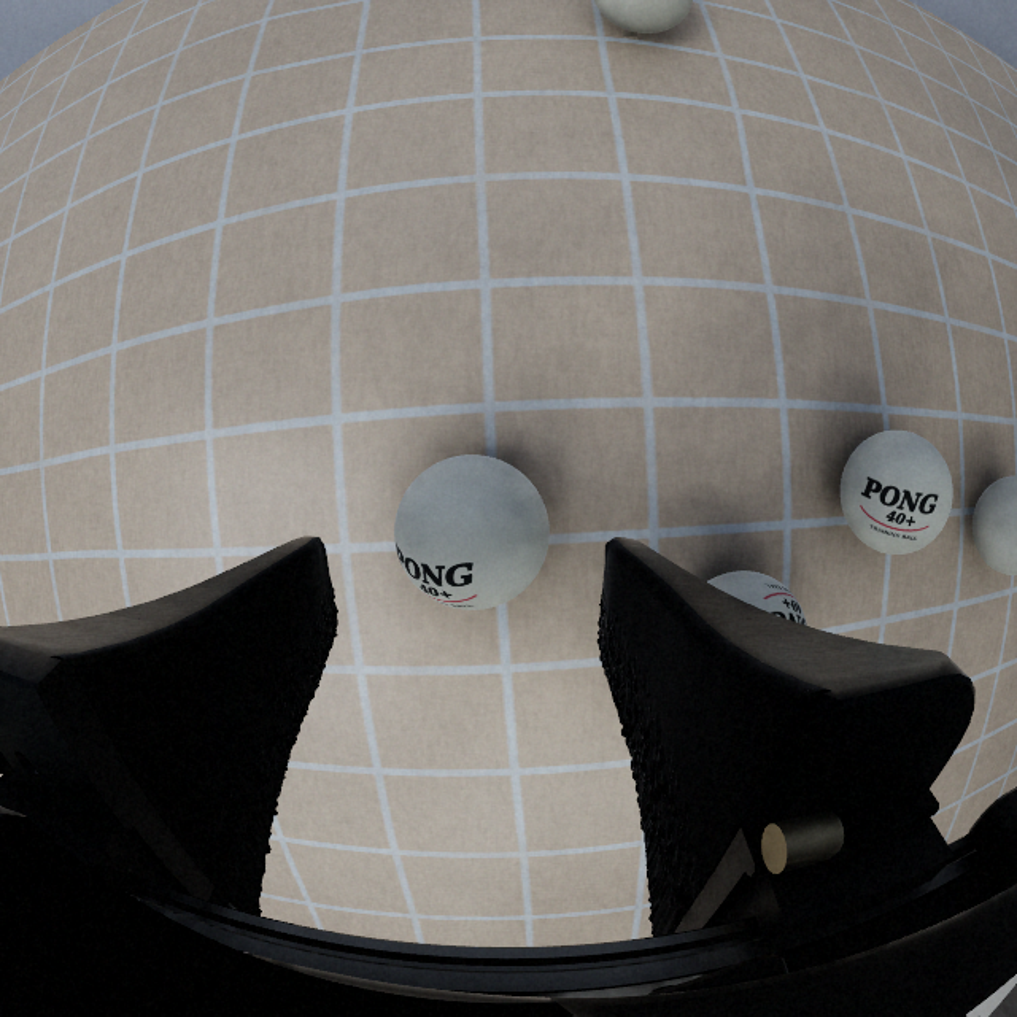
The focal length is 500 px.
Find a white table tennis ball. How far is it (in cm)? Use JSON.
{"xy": [474, 528], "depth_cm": 11.0}
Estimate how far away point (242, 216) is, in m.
0.142
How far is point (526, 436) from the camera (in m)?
0.148
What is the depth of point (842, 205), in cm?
14.1
